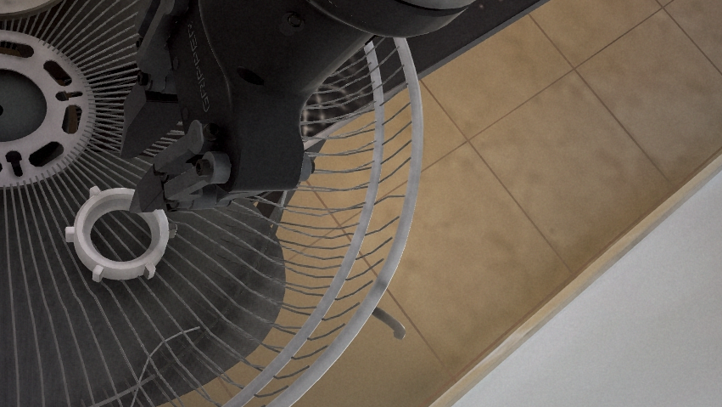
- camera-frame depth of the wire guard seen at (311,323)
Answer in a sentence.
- The z-distance from the camera to the wire guard seen at (311,323) is 331mm.
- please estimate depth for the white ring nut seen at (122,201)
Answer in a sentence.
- The white ring nut seen at (122,201) has a depth from the camera of 344mm.
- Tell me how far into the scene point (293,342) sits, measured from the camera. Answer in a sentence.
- Along the camera's viewing axis, point (293,342) is 324mm out.
